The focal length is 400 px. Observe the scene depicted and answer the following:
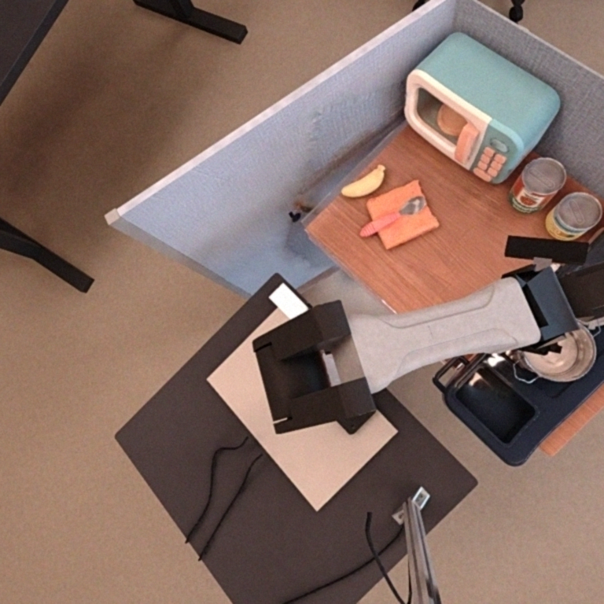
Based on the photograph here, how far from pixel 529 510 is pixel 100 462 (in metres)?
1.55

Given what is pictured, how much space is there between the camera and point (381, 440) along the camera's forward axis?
2.347ft

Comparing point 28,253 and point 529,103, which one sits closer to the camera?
point 529,103

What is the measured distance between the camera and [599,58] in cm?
147.2

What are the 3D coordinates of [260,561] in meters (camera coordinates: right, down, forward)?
(-0.075, 0.471, 0.731)

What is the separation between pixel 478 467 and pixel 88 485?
4.775ft

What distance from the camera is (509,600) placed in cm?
123.6

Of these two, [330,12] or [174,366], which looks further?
[330,12]

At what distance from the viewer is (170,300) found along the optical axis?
1.66m

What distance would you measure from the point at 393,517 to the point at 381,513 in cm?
2.1

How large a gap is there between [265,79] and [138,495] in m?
1.78

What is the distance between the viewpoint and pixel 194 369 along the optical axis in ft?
2.70

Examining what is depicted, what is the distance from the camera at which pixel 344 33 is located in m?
1.71

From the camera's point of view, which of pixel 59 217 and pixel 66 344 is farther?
pixel 59 217

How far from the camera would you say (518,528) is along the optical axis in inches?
49.77

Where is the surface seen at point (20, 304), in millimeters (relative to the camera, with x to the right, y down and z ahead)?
(-1263, 12, 1811)

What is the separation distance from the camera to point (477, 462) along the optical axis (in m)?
1.32
